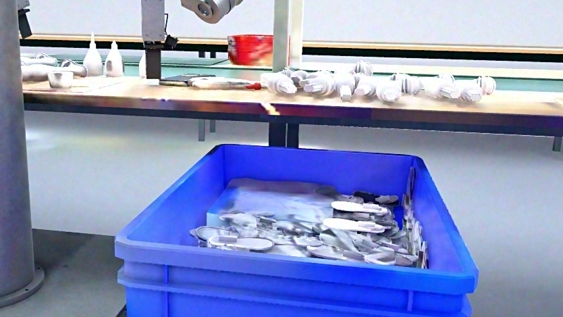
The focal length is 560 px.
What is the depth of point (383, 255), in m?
0.739
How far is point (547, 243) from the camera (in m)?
2.373
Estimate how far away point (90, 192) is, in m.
2.932
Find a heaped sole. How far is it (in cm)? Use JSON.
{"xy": [241, 242], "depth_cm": 77.6}
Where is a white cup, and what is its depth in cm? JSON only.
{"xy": [58, 83], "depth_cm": 109.1}
